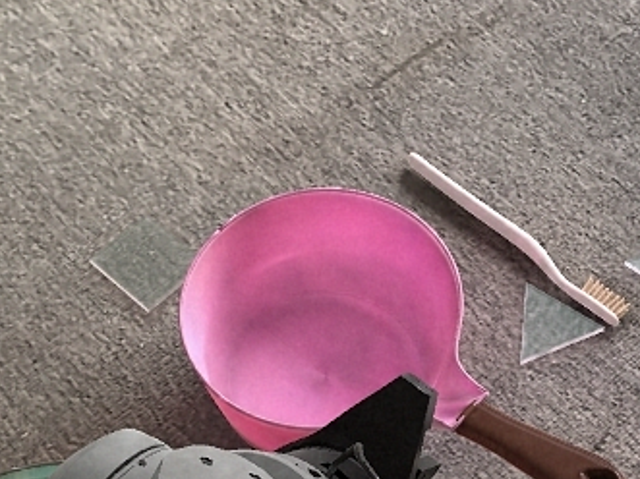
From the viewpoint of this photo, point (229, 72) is 4.4 ft away.
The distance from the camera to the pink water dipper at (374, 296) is 4.1 ft.
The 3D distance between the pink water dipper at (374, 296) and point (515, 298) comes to 0.3 ft.
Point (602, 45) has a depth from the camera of 4.4 ft.
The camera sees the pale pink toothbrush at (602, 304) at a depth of 4.0 ft.
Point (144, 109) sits 4.4 ft from the camera.
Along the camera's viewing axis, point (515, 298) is 4.1 ft out.
